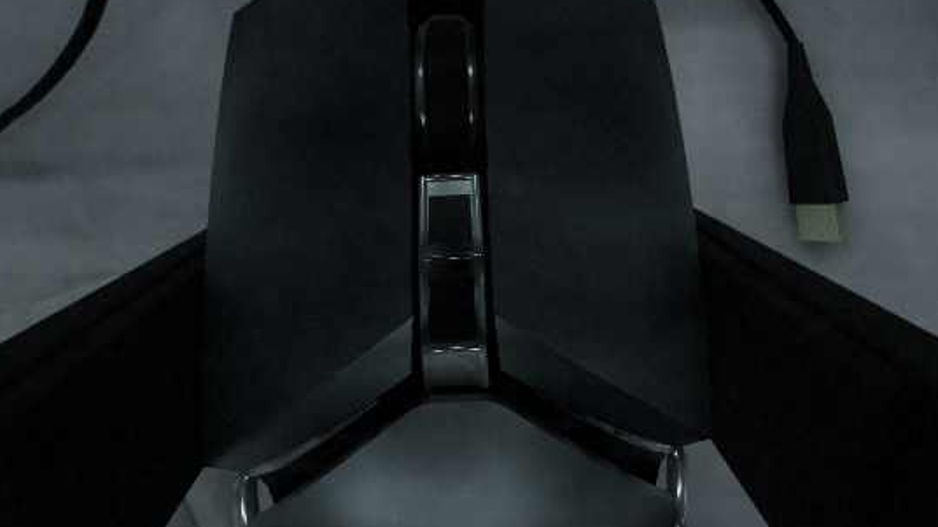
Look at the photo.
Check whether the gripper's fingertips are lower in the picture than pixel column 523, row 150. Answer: Yes.
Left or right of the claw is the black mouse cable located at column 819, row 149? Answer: Right.
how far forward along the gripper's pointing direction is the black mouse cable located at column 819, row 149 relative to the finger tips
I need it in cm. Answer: 6 centimeters.
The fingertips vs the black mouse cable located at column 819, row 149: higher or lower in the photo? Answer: Lower.
